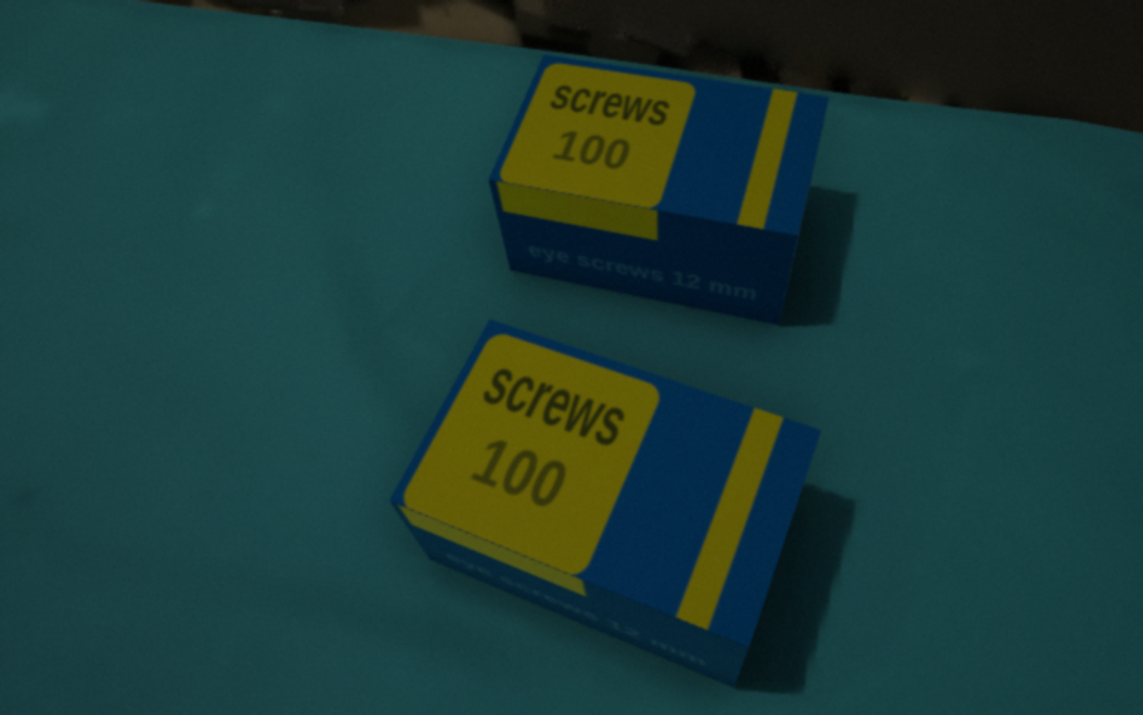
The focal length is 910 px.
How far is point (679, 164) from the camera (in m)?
0.174
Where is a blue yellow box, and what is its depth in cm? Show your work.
Location: (622, 197)
Opposite edges: (501, 149), (804, 211)
Apparent size = sqrt((804 - 501)**2 + (211 - 149)**2) = 309 px
True size ~ 5.9 cm
Depth = focal length * true size / apparent size = 910 * 5.9 / 309 = 17.4 cm
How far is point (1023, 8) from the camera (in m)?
0.408
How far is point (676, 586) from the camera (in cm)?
13.4
